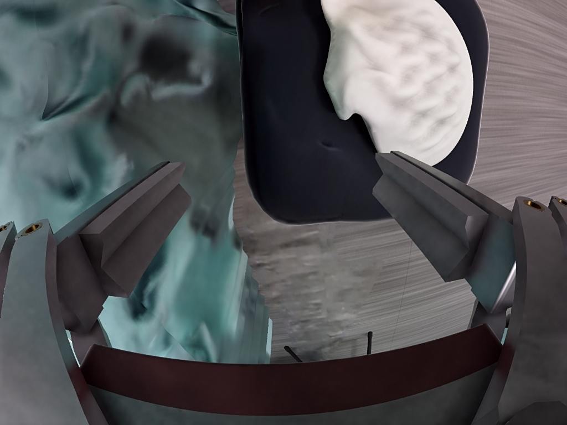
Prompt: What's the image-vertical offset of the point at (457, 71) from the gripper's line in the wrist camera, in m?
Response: up: 0.093 m

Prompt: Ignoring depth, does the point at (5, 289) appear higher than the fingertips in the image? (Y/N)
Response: N

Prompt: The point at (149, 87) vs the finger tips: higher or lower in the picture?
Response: higher

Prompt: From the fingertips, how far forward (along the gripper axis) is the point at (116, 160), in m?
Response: 0.152 m

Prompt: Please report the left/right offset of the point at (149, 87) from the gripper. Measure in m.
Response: left: 0.183 m

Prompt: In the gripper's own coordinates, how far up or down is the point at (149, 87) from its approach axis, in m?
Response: up: 0.066 m

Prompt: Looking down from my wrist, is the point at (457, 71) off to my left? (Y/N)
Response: N

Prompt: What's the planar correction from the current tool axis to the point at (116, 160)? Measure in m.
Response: left: 0.203 m; down: 0.023 m

